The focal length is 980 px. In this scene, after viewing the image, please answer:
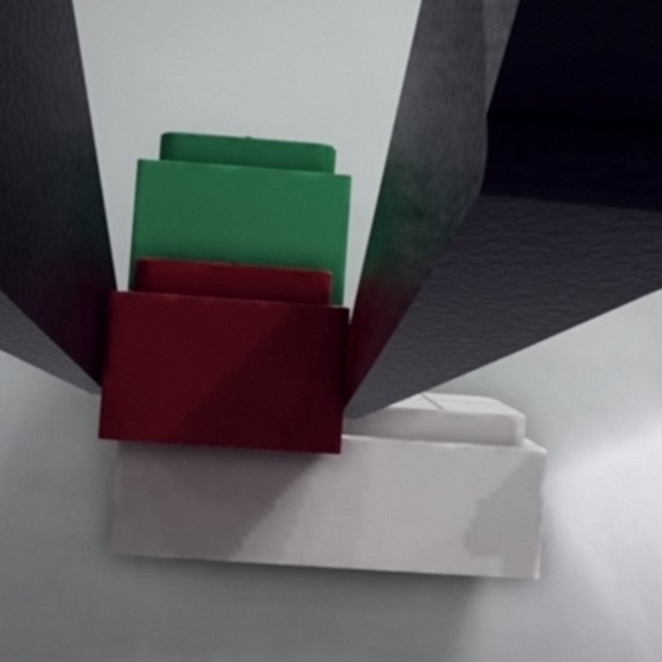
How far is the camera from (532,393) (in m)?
0.20

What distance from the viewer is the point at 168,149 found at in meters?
0.14

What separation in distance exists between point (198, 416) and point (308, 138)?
0.13 meters

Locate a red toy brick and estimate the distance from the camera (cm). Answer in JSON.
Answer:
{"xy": [270, 337], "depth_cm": 12.6}

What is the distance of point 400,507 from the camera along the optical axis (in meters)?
0.14

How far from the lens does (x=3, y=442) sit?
0.18 m

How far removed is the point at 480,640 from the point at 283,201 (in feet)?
0.27

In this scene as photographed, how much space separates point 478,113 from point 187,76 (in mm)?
194

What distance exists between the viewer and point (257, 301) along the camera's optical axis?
0.13 metres

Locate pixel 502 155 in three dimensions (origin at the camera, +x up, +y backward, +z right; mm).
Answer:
(11, -63, 11)

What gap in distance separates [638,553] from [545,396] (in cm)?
3.5

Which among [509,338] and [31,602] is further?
[31,602]

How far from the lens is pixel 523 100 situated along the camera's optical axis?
6.3cm

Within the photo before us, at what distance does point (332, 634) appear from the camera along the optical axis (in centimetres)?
16.3

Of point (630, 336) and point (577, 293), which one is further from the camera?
point (630, 336)

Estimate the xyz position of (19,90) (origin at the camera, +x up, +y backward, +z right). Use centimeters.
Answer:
(2.3, -9.2, -3.0)

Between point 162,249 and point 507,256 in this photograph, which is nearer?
point 507,256

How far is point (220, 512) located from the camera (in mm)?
143
